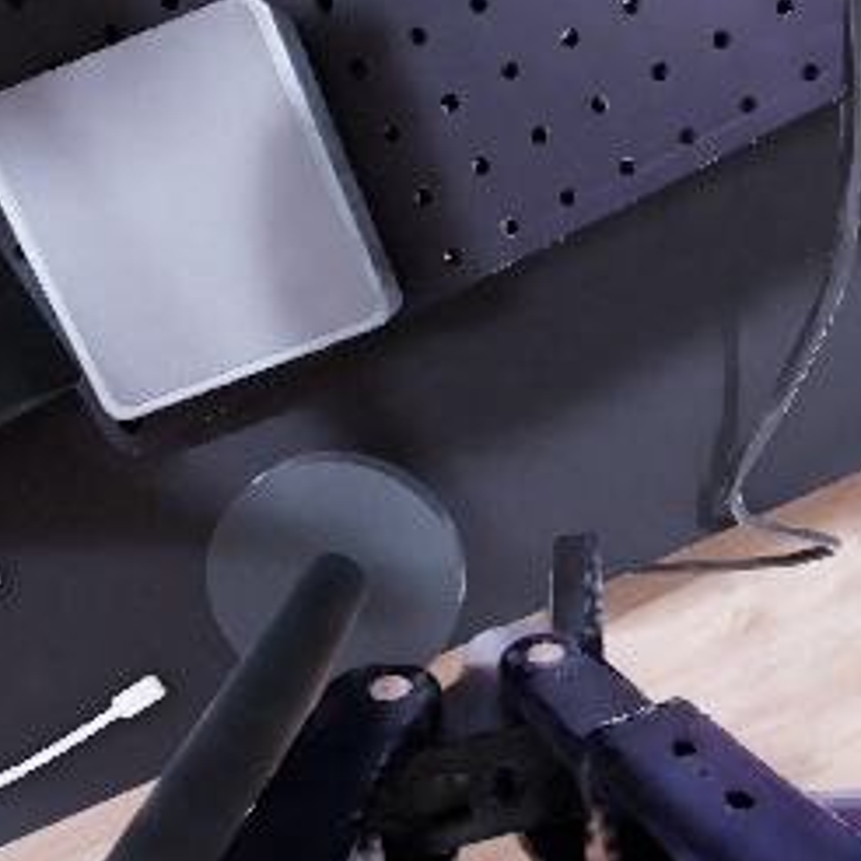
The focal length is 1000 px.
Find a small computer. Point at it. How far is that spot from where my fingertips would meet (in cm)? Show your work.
Where the fingertips would meet: pixel (785, 563), depth ≈ 17.2 cm
Small computer: pixel (225, 239), depth ≈ 35.7 cm
Ahead = object depth − fingertip depth = 35.7 − 17.2 = 18.5 cm
Right of the fingertips ≈ -15.7 cm
Down from the fingertips ≈ -10.7 cm
Distance = √(ahead² + right² + down²) = √(18.5² + (-15.7)² + (-10.7)²) = 26.5 cm
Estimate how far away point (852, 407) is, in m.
0.429
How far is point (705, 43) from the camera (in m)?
0.373
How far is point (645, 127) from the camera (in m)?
0.382
